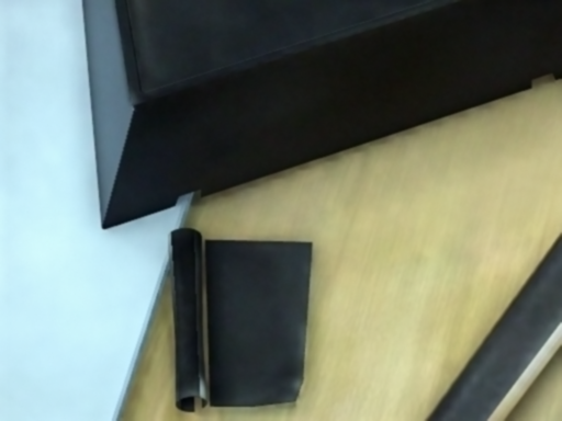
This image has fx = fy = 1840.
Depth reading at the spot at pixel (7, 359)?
48 centimetres
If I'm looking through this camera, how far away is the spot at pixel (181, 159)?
49 centimetres
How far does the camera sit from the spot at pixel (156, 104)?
46 centimetres
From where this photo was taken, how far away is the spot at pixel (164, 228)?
50 centimetres
